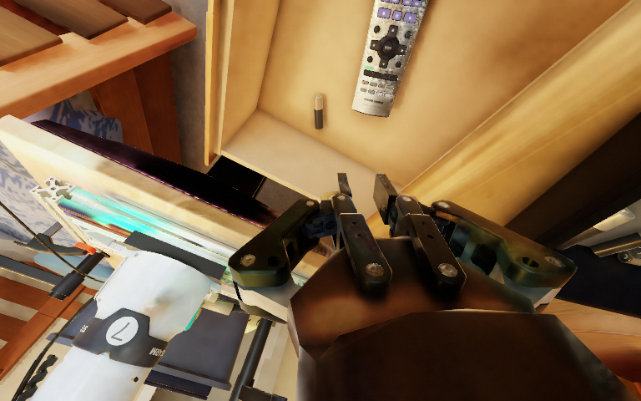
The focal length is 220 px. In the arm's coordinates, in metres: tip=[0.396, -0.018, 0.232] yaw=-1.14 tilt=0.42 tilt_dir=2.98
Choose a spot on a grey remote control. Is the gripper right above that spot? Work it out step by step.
Grey remote control: at (377, 81)
Where the gripper would land: (375, 93)
Offset right in the picture ~ 0.000 m
Offset up in the picture ~ 0.013 m
Picture right, in the arm's axes = (cos(yaw), sin(yaw)) = (cos(-1.14), sin(-1.14)) = (0.418, -0.909)
Picture up, in the arm's axes = (-sin(yaw), cos(yaw)) = (0.909, 0.418)
Move = offset right * picture right + offset up * picture up = 0.000 * (0.418, -0.909) + 0.013 * (0.909, 0.418) = (0.012, 0.005) m
New position = tip + move = (0.396, -0.018) + (0.012, 0.005) = (0.408, -0.013) m
Length of the move = sqrt(0.012**2 + 0.005**2) = 0.013 m
Lined up (within 0.02 m)? 0.013 < 0.02, so yes
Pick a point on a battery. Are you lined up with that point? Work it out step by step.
Battery: at (320, 105)
Where the gripper would land: (375, 93)
Offset right in the picture ~ -0.075 m
Offset up in the picture ~ -0.029 m
Picture right, in the arm's axes = (cos(yaw), sin(yaw)) = (cos(-1.14), sin(-1.14)) = (0.418, -0.909)
Picture up, in the arm's axes = (-sin(yaw), cos(yaw)) = (0.909, 0.418)
Move = offset right * picture right + offset up * picture up = -0.075 * (0.418, -0.909) + (-0.029) * (0.909, 0.418) = (-0.058, 0.056) m
New position = tip + move = (0.396, -0.018) + (-0.058, 0.056) = (0.338, 0.038) m
Length of the move = sqrt((-0.058)**2 + 0.056**2) = 0.081 m
Lined up (within 0.02 m)? 0.081 >= 0.02, so no
